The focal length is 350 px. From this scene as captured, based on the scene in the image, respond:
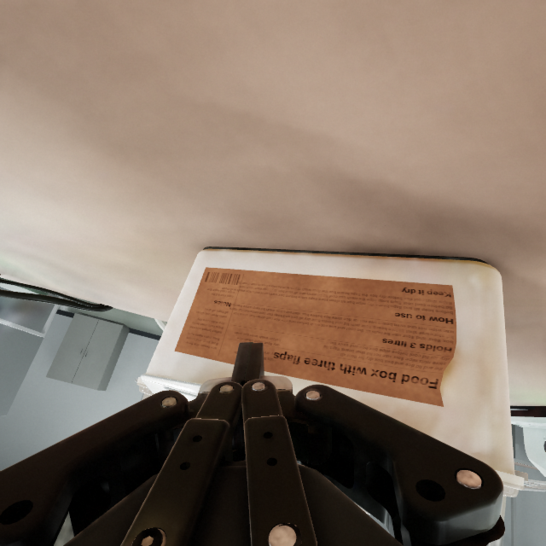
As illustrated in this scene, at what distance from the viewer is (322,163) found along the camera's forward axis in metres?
0.15

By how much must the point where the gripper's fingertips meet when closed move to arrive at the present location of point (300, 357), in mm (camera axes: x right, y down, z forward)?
(25, 6, 30)

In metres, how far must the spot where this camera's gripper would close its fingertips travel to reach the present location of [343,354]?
0.05

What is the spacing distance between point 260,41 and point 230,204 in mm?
99

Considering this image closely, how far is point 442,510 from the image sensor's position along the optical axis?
0.07 m

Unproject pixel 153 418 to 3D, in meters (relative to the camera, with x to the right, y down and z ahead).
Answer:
(-0.036, 0.044, 0.104)

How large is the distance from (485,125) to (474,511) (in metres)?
0.11

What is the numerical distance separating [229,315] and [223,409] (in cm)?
11.9

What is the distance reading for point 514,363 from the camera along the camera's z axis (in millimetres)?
350

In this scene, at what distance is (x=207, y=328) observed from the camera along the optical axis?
226mm

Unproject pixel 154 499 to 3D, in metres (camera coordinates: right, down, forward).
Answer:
(-0.025, 0.047, 0.072)

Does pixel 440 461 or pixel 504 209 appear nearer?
pixel 440 461

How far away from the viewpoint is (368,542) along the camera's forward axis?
0.07 m

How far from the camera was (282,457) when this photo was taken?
81 mm

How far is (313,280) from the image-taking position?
215mm

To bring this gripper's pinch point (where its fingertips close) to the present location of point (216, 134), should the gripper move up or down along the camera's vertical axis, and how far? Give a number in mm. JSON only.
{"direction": "up", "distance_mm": 100}

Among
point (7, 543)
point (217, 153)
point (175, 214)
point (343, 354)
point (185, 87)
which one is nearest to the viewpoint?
point (7, 543)

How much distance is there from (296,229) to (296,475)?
0.484 feet

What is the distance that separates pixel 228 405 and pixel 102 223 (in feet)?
0.70

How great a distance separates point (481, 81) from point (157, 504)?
5.35 inches

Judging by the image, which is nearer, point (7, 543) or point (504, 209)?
point (7, 543)

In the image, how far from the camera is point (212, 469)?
82 mm

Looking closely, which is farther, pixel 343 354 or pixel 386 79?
pixel 343 354

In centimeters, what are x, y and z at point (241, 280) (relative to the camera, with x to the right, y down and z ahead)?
(-2.2, 0.5, 23.4)

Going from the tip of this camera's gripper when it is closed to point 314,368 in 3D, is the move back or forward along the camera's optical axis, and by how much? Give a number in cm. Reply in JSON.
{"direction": "forward", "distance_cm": 2.5}

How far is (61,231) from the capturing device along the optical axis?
30.9 cm

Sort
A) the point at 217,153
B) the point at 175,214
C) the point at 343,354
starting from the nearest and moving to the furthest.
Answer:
the point at 217,153, the point at 343,354, the point at 175,214
